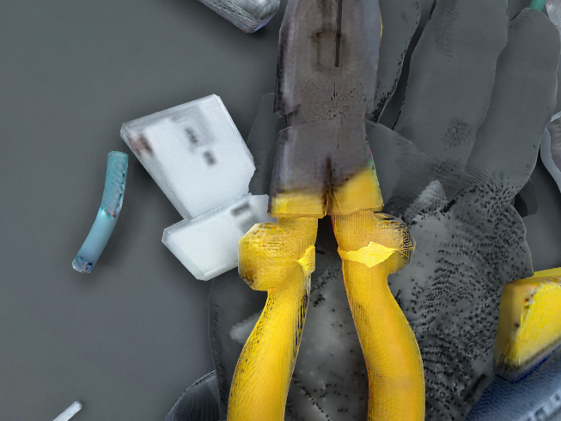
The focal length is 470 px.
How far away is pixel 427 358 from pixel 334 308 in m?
0.043

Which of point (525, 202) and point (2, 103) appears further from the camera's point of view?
point (525, 202)

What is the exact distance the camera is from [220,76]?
154mm

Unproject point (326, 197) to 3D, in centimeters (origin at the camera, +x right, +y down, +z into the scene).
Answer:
(1.2, -0.3, 12.5)

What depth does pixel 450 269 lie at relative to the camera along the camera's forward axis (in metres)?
0.164

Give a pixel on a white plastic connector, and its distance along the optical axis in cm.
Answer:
(173, 142), 13.5 cm

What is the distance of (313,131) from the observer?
12.4 cm

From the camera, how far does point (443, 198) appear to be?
0.160 meters

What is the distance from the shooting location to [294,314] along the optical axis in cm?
12.1

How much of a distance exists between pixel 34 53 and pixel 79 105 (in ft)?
0.061

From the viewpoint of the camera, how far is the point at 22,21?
0.134 meters

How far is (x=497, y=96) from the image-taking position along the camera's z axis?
172mm

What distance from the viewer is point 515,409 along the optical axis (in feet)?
0.531

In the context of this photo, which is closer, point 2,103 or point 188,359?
point 2,103

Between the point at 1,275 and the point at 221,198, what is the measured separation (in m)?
0.069

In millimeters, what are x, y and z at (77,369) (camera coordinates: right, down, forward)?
(-64, 50, 143)

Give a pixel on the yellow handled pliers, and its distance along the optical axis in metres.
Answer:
[319, 40], 0.126 metres

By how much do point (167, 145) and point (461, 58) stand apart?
0.334 ft

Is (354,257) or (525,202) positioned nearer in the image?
(354,257)
